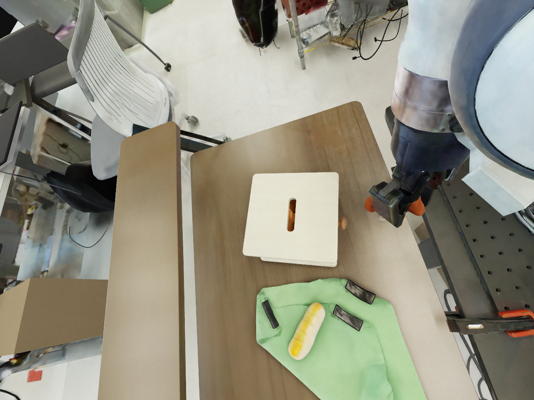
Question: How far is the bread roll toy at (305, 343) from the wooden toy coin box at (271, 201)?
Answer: 24.4 centimetres

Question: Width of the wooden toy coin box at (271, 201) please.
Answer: 17.1 centimetres

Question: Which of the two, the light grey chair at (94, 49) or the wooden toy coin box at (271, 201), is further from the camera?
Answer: The light grey chair

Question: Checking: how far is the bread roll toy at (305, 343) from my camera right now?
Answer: 39.9 centimetres

